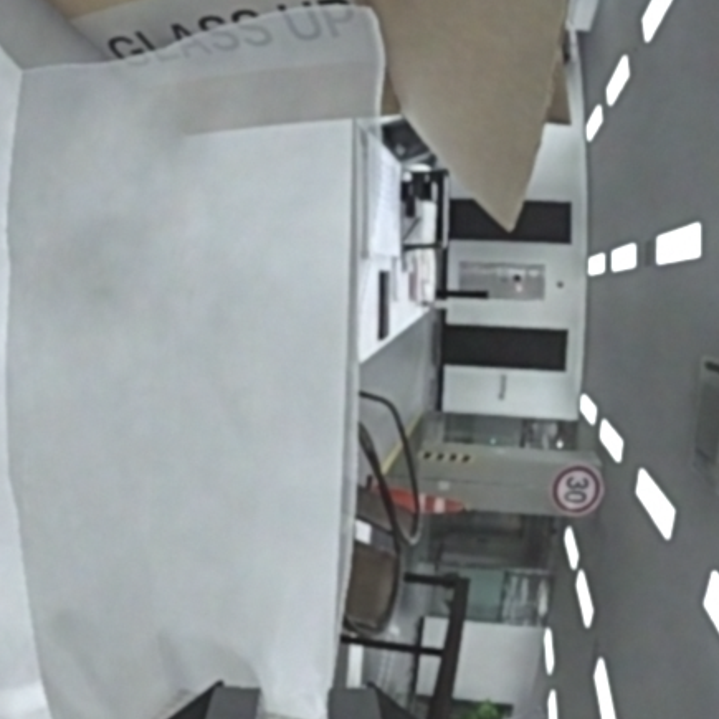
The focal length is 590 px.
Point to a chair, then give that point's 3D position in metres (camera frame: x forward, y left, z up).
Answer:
[376,587], at (1.567, -0.053, -0.639)

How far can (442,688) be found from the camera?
132.4cm

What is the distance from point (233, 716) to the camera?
5.9 centimetres

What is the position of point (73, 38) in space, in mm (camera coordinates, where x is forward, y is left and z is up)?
(165, 97, 112)

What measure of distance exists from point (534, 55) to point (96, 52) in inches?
6.13

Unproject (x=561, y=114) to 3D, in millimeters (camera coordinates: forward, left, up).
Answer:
(224, -86, 102)

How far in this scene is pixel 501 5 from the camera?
4.11 inches

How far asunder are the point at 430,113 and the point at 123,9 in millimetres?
108

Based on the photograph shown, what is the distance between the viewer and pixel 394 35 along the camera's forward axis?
6.17 inches

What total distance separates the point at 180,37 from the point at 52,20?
0.045 metres

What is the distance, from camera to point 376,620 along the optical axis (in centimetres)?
144.5

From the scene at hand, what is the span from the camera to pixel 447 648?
4.981 ft

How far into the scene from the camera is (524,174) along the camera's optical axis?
0.549ft

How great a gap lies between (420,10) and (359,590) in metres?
1.586

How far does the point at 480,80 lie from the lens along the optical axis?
13.9 cm
